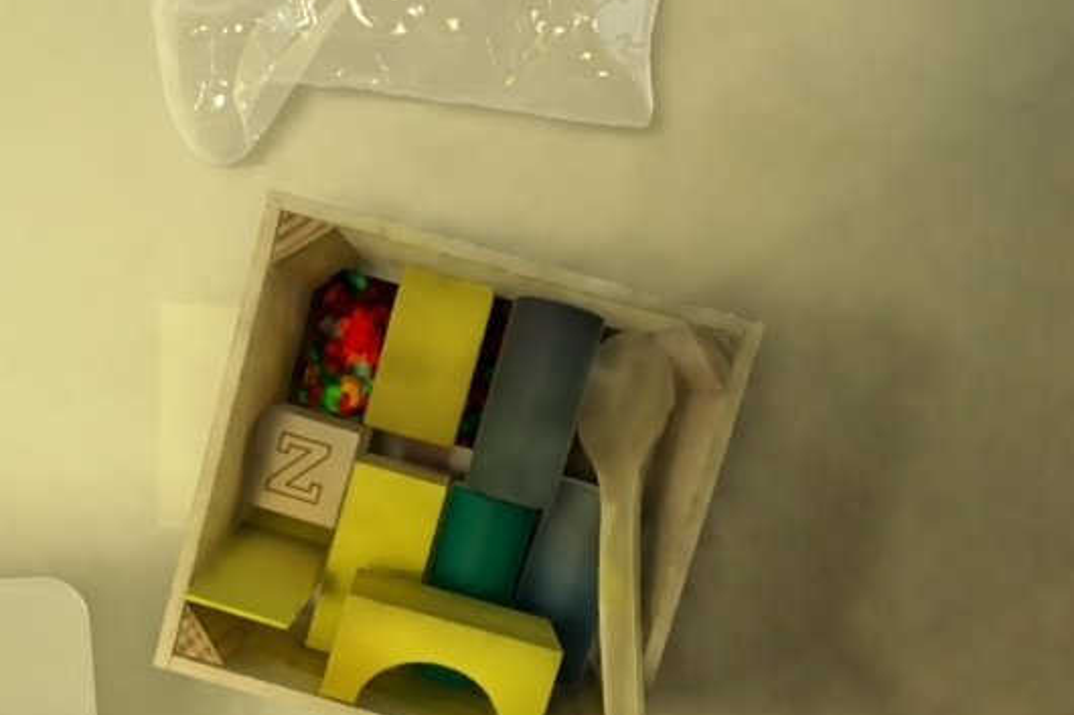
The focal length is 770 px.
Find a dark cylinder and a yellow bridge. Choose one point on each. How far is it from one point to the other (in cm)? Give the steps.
Dark cylinder: at (560, 343), depth ≈ 22.4 cm
Yellow bridge: at (400, 620), depth ≈ 20.8 cm
Gap in the image plane ≈ 8.9 cm
Depth gap = 22.4 − 20.8 = 1.6 cm
Distance = √(gap in the image plane² + depth gap²) = √(8.9² + 1.6²) = 9.0 cm
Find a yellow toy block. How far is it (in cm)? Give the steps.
Pixel: (392, 489)
Opposite edges: (332, 548), (423, 573)
Span in pixels = √((423 − 332)² + (573 − 548)²) = 94 px
Real span ≈ 2.9 cm
Distance = focal length × real span ÷ span in pixels = 770 × 2.9 ÷ 94 = 23.8 cm
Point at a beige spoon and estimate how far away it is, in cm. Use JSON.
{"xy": [631, 365], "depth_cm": 25.0}
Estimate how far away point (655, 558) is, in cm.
21.9
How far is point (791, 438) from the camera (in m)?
0.26
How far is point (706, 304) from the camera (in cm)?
25.8
